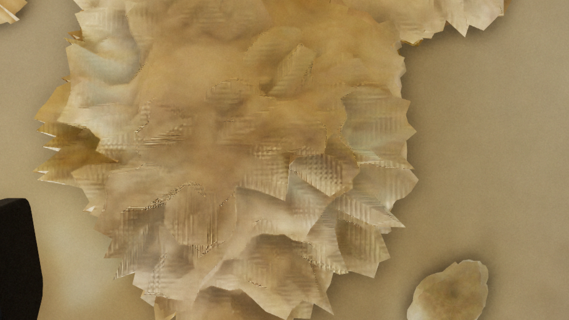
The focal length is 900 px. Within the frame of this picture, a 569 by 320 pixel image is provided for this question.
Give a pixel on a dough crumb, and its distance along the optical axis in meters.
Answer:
(440, 316), 0.159 meters

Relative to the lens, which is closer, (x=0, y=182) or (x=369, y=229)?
(x=369, y=229)

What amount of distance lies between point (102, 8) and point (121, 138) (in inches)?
0.83

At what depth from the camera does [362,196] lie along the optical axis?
0.453 feet

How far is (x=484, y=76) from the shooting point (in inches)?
6.62

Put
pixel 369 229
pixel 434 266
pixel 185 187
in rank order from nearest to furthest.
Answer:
pixel 185 187 → pixel 369 229 → pixel 434 266

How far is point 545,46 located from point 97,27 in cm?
8.4

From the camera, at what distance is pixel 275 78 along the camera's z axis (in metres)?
0.131

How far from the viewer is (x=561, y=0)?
16.9 cm

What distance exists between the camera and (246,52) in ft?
0.431

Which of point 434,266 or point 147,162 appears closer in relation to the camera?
point 147,162

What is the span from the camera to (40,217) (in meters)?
0.166

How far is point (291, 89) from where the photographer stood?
5.10 inches

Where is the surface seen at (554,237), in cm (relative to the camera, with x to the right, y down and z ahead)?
(5.0, 1.4, 16.6)

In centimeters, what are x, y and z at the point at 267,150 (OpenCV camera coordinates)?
(-0.2, -0.1, 12.2)

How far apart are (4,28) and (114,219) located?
0.204 feet

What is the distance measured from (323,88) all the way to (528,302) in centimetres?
6.3

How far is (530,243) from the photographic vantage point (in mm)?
166
